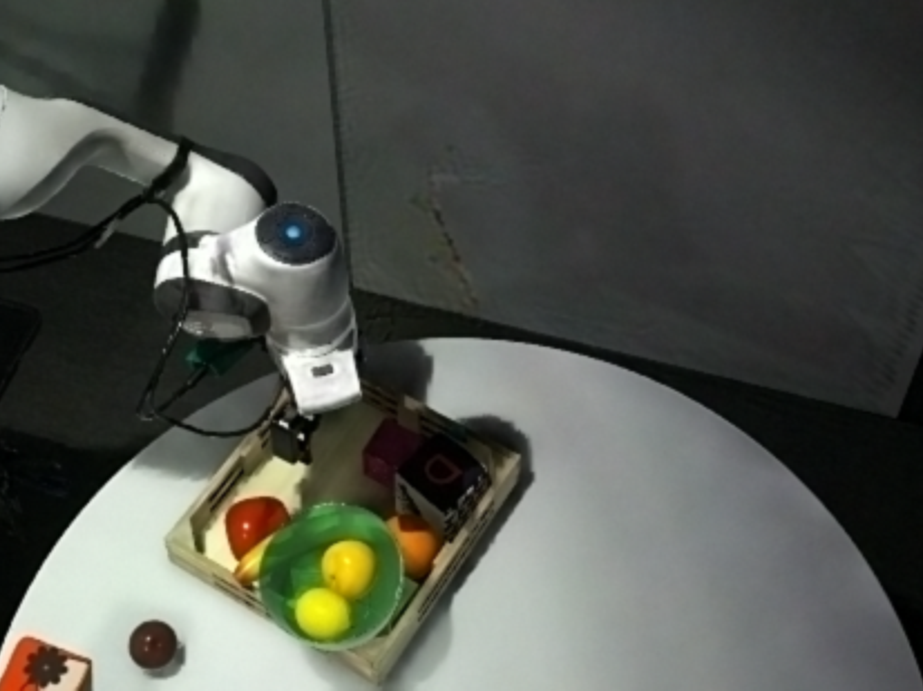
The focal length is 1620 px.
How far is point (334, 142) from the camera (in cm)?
265.9
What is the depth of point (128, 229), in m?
3.032
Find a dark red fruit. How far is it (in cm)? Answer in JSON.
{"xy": [148, 651], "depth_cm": 171.0}
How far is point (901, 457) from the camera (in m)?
2.759
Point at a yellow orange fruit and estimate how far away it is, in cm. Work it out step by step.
Location: (349, 573)
Opposite edges: (349, 541), (349, 599)
Size in the image = 599 − 541 = 58 px
Real size ≈ 5.9 cm
Depth = focal length × real size ÷ size in the image = 1620 × 5.9 ÷ 58 = 164.8 cm
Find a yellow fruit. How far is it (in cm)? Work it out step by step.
Location: (322, 609)
Opposite edges: (295, 614), (353, 614)
Size in the image = 353 − 295 = 58 px
Real size ≈ 6.0 cm
Depth = focal length × real size ÷ size in the image = 1620 × 6.0 ÷ 58 = 167.6 cm
